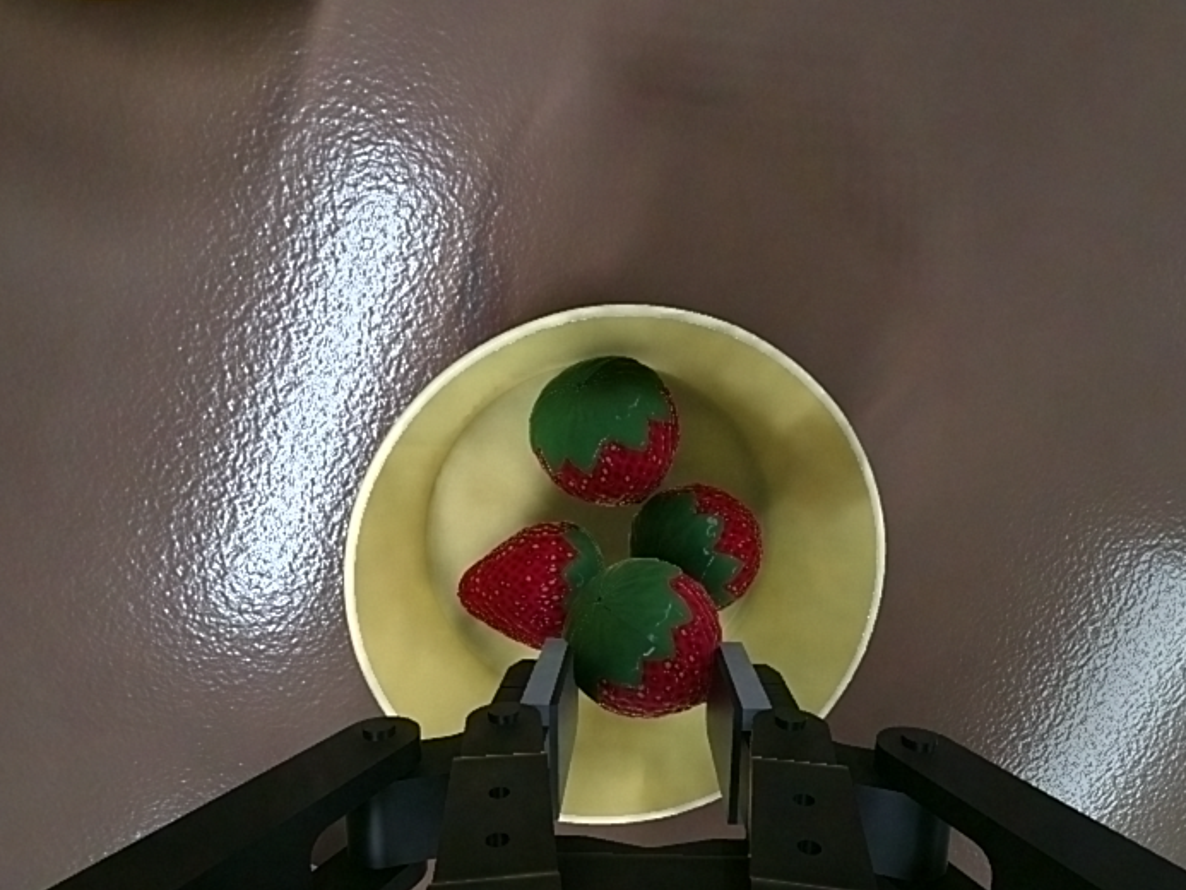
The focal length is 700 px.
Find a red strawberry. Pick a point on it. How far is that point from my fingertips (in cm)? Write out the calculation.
Where the fingertips would meet: at (643, 693), depth: about 15.1 cm
Red strawberry: at (620, 623), depth: about 14.0 cm
Ahead = object depth - fingertip depth = 14.0 - 15.1 = -1.1 cm
Right of the fingertips: about -0.5 cm
Down from the fingertips: about -1.6 cm
Straight-line distance = sqrt(ahead^2 + right^2 + down^2) = sqrt((-1.1)^2 + (-0.5)^2 + (-1.6)^2) = 2.0 cm
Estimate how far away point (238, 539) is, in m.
0.181
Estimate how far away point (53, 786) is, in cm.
19.1
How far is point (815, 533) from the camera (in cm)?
17.9
